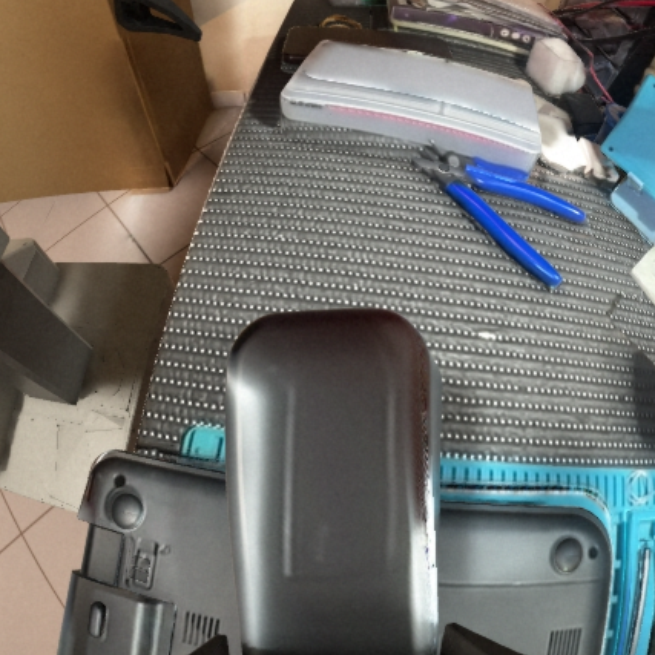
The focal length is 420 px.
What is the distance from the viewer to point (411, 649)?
0.083 metres

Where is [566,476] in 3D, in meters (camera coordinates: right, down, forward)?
(0.122, 0.073, 0.180)

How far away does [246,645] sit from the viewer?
0.275 feet

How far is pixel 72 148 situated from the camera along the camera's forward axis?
3.474 feet

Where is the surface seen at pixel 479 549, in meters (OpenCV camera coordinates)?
(0.060, 0.085, 0.141)

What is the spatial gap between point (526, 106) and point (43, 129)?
1305 millimetres

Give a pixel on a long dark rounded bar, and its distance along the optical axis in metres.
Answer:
(309, 537), 0.094 metres

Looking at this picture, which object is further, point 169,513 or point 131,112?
point 131,112

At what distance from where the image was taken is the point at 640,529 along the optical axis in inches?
6.49

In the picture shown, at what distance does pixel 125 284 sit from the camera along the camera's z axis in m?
0.770

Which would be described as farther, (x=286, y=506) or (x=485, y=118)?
(x=485, y=118)

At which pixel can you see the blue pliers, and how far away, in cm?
(445, 175), 26.4 cm

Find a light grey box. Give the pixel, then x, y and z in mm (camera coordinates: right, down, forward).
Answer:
(479, 109), at (107, -154, 257)

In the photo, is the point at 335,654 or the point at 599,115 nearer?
the point at 335,654

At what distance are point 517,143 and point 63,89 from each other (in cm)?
117.0

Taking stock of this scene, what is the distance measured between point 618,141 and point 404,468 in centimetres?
29.6

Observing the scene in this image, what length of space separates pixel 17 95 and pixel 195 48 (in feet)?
1.986

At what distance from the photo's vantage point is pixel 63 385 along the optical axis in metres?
0.618

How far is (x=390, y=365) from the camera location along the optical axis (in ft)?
0.367

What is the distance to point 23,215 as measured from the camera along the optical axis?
3.978 feet
